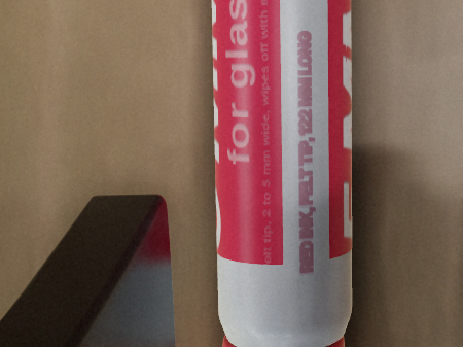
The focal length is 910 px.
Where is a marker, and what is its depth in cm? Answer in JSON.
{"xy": [280, 254], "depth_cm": 10.6}
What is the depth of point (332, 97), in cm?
10.9
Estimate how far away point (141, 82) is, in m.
0.12
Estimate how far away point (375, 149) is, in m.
0.12
